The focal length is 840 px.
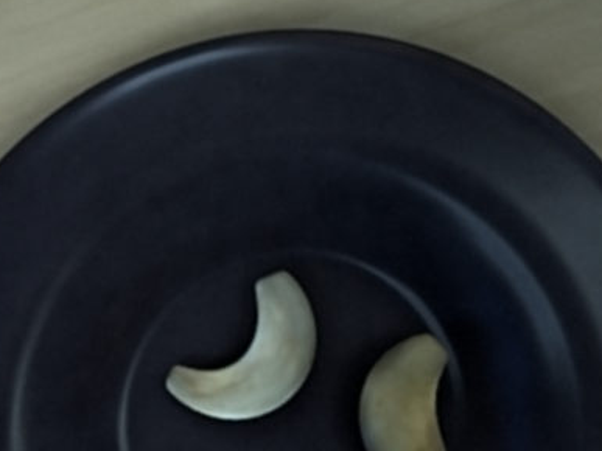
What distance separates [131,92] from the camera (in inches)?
4.41

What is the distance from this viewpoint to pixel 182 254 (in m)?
0.119

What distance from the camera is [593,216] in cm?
11.9

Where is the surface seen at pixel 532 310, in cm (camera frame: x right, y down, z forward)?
(3.1, 1.1, 11.9)

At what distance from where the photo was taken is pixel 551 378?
11.9 cm

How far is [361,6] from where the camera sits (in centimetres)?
13.7

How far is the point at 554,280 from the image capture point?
0.387 ft

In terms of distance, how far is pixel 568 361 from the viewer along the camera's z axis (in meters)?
0.118

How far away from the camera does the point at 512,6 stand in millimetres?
140

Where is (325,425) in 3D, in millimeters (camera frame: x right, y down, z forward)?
(3, 29, 123)

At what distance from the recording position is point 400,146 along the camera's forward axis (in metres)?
0.116

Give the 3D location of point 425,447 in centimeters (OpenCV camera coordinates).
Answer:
(1.6, 3.0, 11.6)
